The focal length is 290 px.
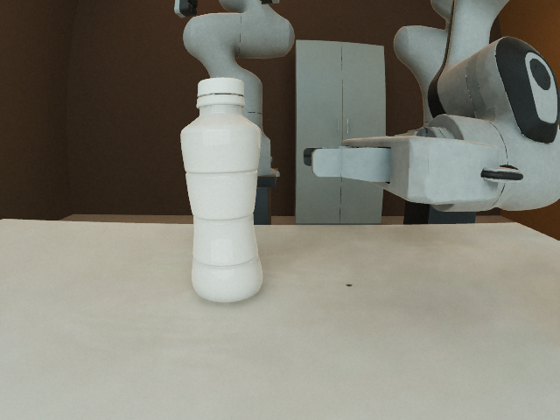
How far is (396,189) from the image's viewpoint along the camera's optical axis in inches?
6.08

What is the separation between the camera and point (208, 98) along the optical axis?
0.20 meters

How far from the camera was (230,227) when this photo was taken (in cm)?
22.0

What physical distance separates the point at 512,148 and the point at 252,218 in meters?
0.24

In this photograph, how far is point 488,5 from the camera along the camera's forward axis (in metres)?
0.24

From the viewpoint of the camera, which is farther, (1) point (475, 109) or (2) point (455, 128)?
(1) point (475, 109)

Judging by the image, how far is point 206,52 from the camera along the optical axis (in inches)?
20.85

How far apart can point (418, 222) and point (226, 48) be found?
59.1 centimetres

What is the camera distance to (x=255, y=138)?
8.44 inches

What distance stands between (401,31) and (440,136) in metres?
0.52

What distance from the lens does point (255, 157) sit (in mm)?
219

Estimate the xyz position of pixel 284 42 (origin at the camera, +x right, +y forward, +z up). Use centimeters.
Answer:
(1.1, 55.5, 37.0)

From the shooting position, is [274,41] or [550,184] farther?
[274,41]

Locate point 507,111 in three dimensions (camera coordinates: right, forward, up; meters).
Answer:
(0.203, 0.188, 0.088)

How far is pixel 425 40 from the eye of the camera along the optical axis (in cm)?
51.0

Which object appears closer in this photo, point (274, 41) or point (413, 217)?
point (274, 41)

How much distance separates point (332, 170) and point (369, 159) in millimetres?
25
